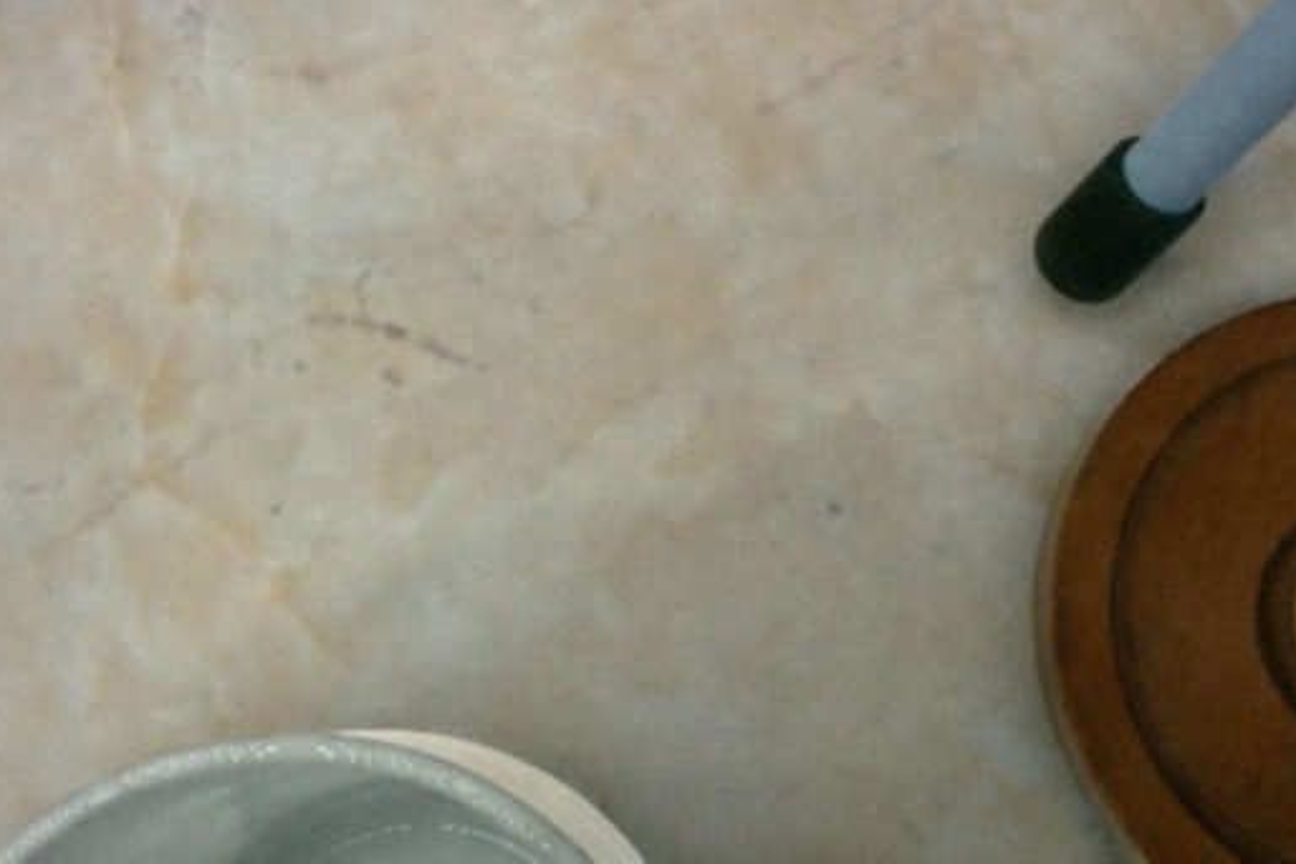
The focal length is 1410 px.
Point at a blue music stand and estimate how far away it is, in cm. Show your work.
Position in the image: (1193, 157)
Edge pixels: (1203, 70), (1267, 134)
Size in pixels = sqrt((1267 - 1203)^2 + (134 - 70)^2) = 91 px
Physical size: about 1.3 cm
Distance from the camera = focal length * physical size / size in pixels = 1410 * 1.3 / 91 = 20.1 cm
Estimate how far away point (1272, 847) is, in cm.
21.9
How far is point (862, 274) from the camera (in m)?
0.25
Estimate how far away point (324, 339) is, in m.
0.24
